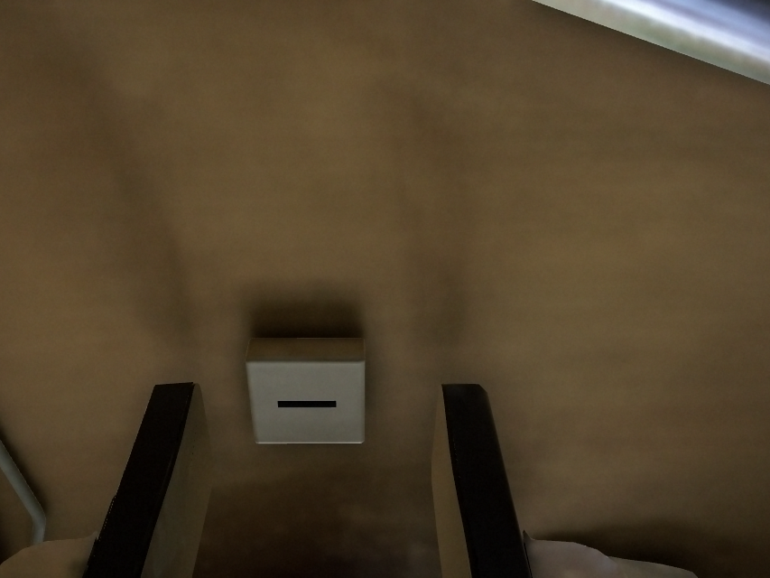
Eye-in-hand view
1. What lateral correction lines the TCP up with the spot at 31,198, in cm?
left by 4.1 cm
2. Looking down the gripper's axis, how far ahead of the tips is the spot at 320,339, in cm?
0.8 cm
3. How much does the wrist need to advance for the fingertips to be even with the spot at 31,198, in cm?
1.0 cm
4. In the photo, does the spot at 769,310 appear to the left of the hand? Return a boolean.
false
